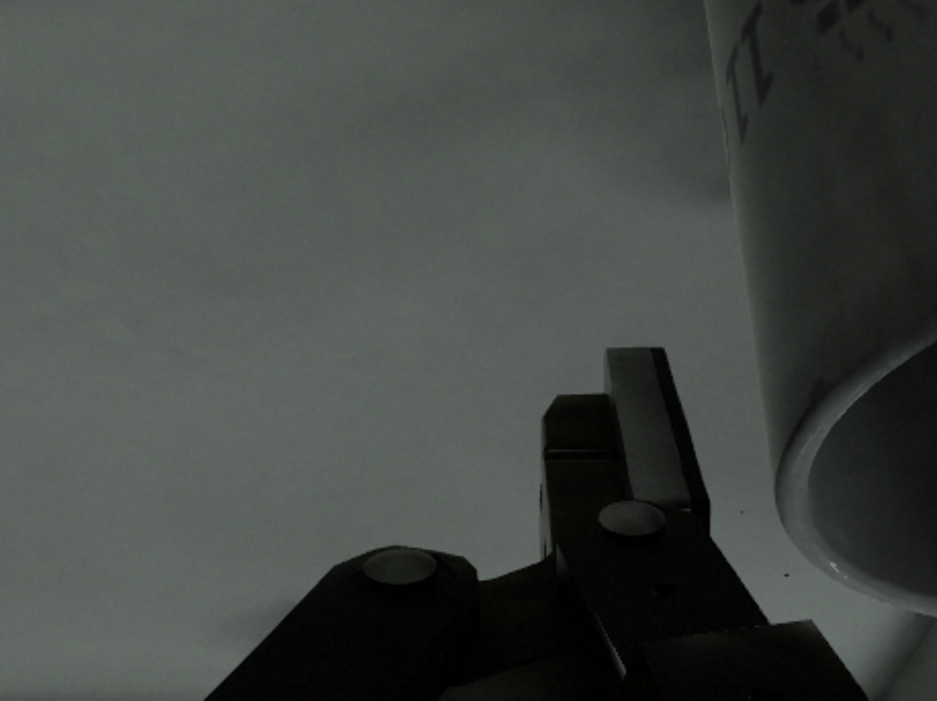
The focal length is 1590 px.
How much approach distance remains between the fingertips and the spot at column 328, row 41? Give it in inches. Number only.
3.5
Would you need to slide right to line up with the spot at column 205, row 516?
No
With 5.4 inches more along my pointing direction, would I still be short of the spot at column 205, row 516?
Yes
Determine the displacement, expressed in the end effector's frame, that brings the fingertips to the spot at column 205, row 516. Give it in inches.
3.9 left, 4.0 down, 6.8 forward
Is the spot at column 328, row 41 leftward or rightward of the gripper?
left
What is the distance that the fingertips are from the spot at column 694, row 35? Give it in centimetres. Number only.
9.2
